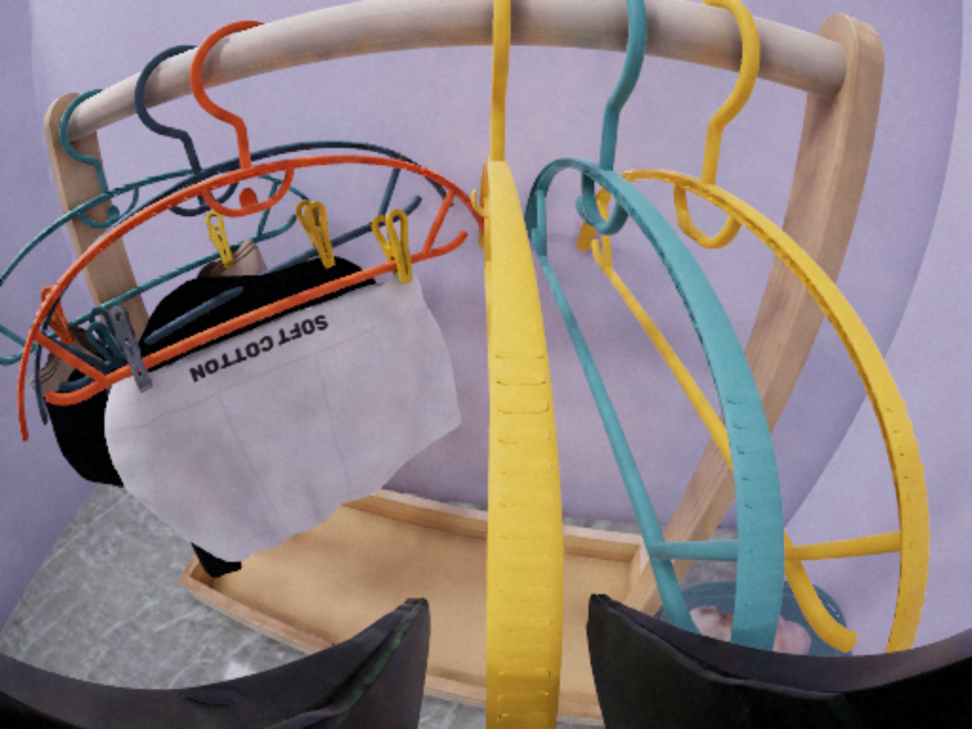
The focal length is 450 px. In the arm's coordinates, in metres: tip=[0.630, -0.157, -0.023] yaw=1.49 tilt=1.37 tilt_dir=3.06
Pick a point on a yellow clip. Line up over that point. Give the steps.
Yellow clip: at (317, 232)
Spot straight below the gripper: (508, 613)
Error right in the image ≈ -0.128 m
Error up in the image ≈ 0.256 m
Image right, in the arm's axes = (cos(yaw), sin(yaw)) = (cos(1.49), sin(1.49)) = (0.081, 0.997)
Image up, in the arm's axes = (-sin(yaw), cos(yaw)) = (-0.997, 0.081)
Move = error right × image right + error up × image up = -0.128 × (0.081, 0.997) + 0.256 × (-0.997, 0.081) = (-0.266, -0.107) m
Goal = tip + move = (0.630, -0.157) + (-0.266, -0.107) = (0.364, -0.264) m
Length of the move = √((-0.266)² + (-0.107)²) = 0.287 m
Lined up before moving (within 0.02 m)? 0.287 ≥ 0.02, so no
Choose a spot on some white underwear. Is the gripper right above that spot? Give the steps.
White underwear: at (350, 393)
Spot straight below the gripper: (508, 613)
Error right in the image ≈ -0.108 m
Error up in the image ≈ 0.208 m
Image right, in the arm's axes = (cos(yaw), sin(yaw)) = (cos(1.49), sin(1.49)) = (0.081, 0.997)
Image up, in the arm's axes = (-sin(yaw), cos(yaw)) = (-0.997, 0.081)
Move = error right × image right + error up × image up = -0.108 × (0.081, 0.997) + 0.208 × (-0.997, 0.081) = (-0.216, -0.091) m
Goal = tip + move = (0.630, -0.157) + (-0.216, -0.091) = (0.414, -0.248) m
Length of the move = √((-0.216)² + (-0.091)²) = 0.234 m
Lined up (within 0.02 m)? 0.234 ≥ 0.02, so no
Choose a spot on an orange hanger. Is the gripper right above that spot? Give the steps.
Orange hanger: at (173, 200)
Spot straight below the gripper: (508, 613)
Error right in the image ≈ -0.174 m
Error up in the image ≈ 0.161 m
Image right, in the arm's axes = (cos(yaw), sin(yaw)) = (cos(1.49), sin(1.49)) = (0.081, 0.997)
Image up, in the arm's axes = (-sin(yaw), cos(yaw)) = (-0.997, 0.081)
Move = error right × image right + error up × image up = -0.174 × (0.081, 0.997) + 0.161 × (-0.997, 0.081) = (-0.175, -0.160) m
Goal = tip + move = (0.630, -0.157) + (-0.175, -0.160) = (0.455, -0.317) m
Length of the move = √((-0.175)² + (-0.160)²) = 0.237 m
Lined up (within 0.02 m)? 0.237 ≥ 0.02, so no
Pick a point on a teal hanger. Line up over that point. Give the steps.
Teal hanger: at (88, 160)
Spot straight below the gripper: (508, 613)
Error right in the image ≈ -0.312 m
Error up in the image ≈ 0.229 m
Image right, in the arm's axes = (cos(yaw), sin(yaw)) = (cos(1.49), sin(1.49)) = (0.081, 0.997)
Image up, in the arm's axes = (-sin(yaw), cos(yaw)) = (-0.997, 0.081)
Move = error right × image right + error up × image up = -0.312 × (0.081, 0.997) + 0.229 × (-0.997, 0.081) = (-0.254, -0.293) m
Goal = tip + move = (0.630, -0.157) + (-0.254, -0.293) = (0.376, -0.450) m
Length of the move = √((-0.254)² + (-0.293)²) = 0.388 m
Lined up before moving (within 0.02 m)? 0.388 ≥ 0.02, so no
